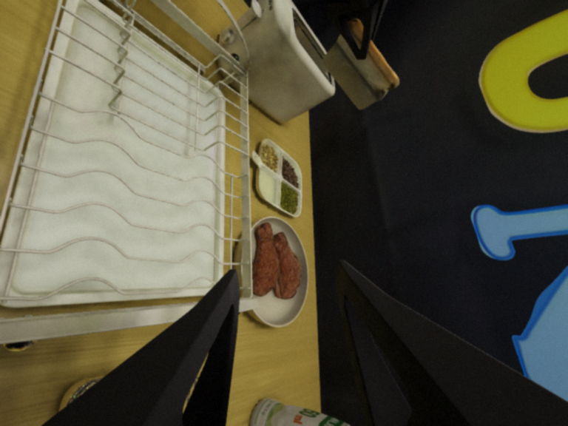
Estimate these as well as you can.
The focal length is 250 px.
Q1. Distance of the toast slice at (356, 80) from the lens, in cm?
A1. ~42.4cm

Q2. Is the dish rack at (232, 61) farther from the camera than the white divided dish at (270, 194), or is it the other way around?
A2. The white divided dish

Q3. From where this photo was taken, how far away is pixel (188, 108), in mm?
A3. ~425mm

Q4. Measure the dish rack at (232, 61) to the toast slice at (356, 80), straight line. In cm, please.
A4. ~21.8cm

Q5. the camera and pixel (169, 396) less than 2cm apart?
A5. No

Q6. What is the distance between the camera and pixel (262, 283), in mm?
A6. ~474mm

